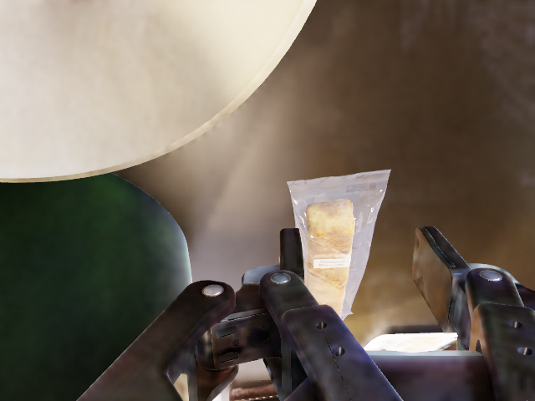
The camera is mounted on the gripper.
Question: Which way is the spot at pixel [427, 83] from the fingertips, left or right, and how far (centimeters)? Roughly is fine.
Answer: right 3 cm

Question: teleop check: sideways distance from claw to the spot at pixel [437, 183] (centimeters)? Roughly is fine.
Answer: right 5 cm

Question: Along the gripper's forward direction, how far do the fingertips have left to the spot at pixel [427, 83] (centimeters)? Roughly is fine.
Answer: 3 cm

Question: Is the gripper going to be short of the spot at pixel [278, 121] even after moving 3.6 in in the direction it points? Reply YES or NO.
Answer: NO

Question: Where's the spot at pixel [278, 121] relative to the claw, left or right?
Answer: left

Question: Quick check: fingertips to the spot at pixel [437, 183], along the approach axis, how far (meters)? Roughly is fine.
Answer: 0.07 m

